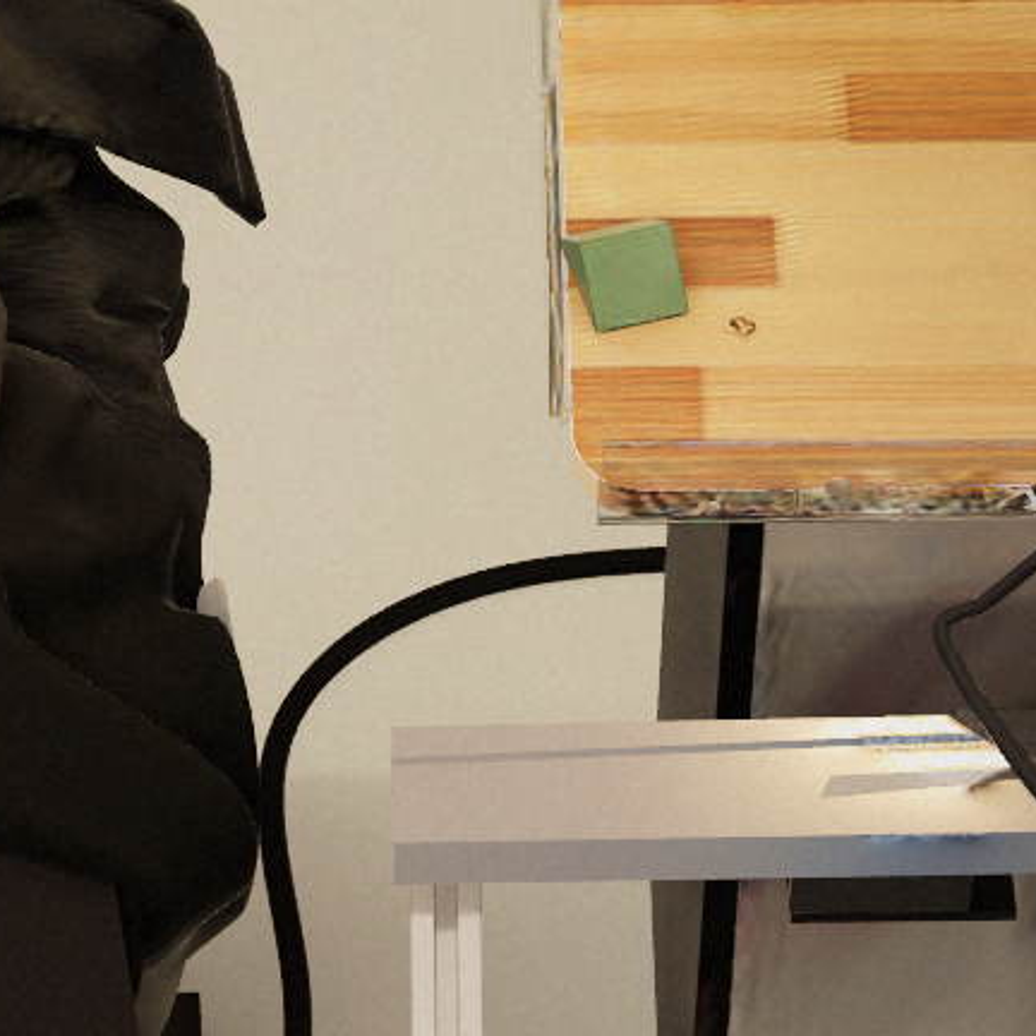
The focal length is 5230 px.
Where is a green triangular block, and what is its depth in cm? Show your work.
Pixel: (641, 269)
Endpoints: (575, 286), (680, 263)
Apparent size = √((680 − 575)² + (286 − 263)²) = 107 px
Physical size ≈ 3.2 cm
Distance = focal length × physical size ÷ apparent size = 5230 × 3.2 ÷ 107 = 156.4 cm
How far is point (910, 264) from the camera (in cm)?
157.7
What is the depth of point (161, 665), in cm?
152.4
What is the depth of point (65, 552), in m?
1.516
